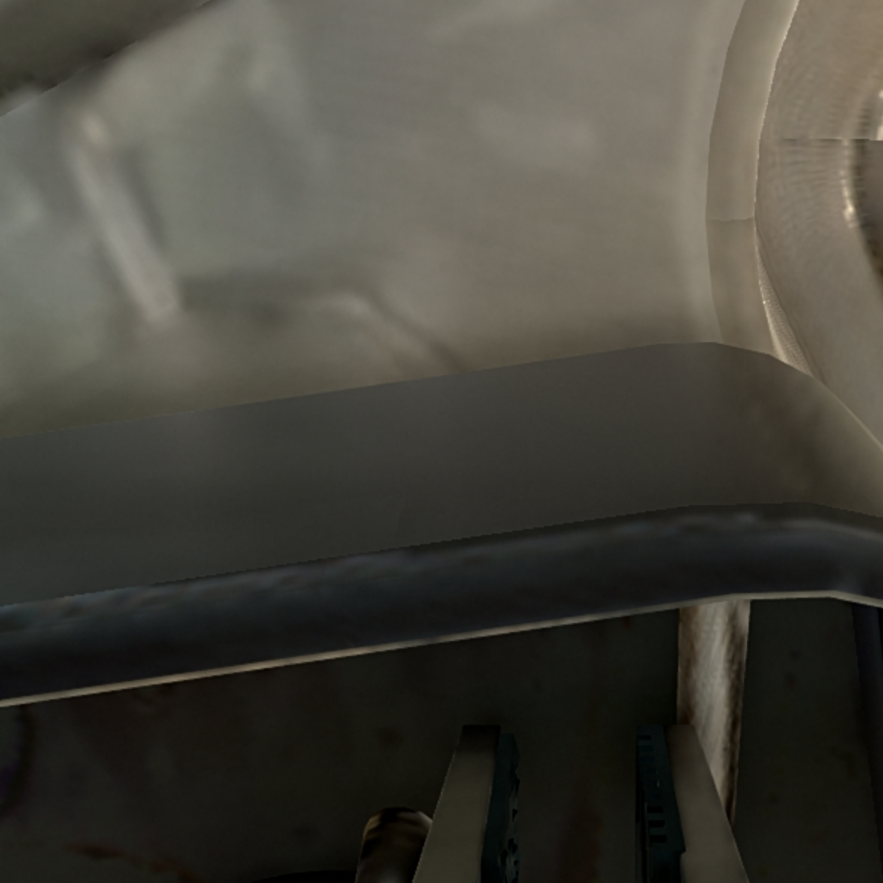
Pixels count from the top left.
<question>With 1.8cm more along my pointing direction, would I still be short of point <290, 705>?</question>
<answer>No</answer>
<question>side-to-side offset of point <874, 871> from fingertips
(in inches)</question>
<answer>Right: 1.9in</answer>
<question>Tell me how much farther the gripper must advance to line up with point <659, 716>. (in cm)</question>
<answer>Approx. 0.8cm</answer>
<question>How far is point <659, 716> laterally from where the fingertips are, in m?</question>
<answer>Right: 0.013m</answer>
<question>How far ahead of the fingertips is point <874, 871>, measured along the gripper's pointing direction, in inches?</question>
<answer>Approx. 0.6in</answer>
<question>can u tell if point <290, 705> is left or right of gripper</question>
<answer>Left</answer>
